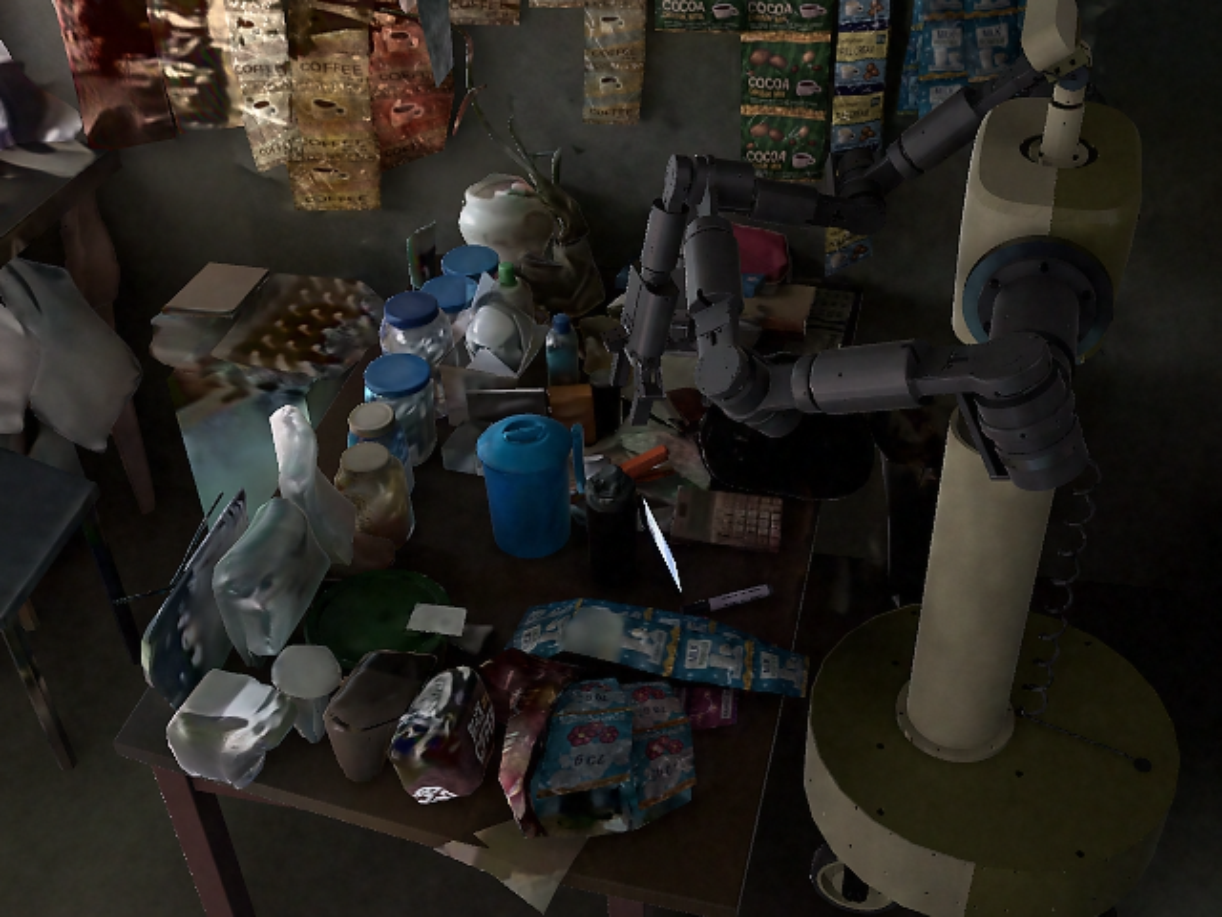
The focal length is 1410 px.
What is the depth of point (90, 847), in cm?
261.7
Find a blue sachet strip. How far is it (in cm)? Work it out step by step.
Location: (692, 660)
Edge pixels: (523, 625), (807, 670)
Apparent size = √((807 − 523)² + (670 − 625)²) = 288 px
True size ≈ 38.9 cm
Depth = focal length × true size / apparent size = 1410 × 38.9 / 288 = 190.4 cm
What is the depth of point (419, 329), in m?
2.304
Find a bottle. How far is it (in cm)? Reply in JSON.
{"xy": [568, 360], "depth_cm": 230.0}
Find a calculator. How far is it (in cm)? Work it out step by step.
Location: (715, 524)
Edge pixels: (674, 514), (780, 526)
Apparent size = √((780 − 674)² + (526 − 514)²) = 107 px
True size ≈ 16.4 cm
Depth = focal length × true size / apparent size = 1410 × 16.4 / 107 = 216.1 cm
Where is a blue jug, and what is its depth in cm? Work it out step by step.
Location: (526, 512)
Edge pixels: (491, 513), (570, 505)
Apparent size = √((570 − 491)² + (513 − 505)²) = 79 px
True size ≈ 12.0 cm
Depth = focal length × true size / apparent size = 1410 × 12.0 / 79 = 214.2 cm
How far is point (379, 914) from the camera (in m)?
2.488
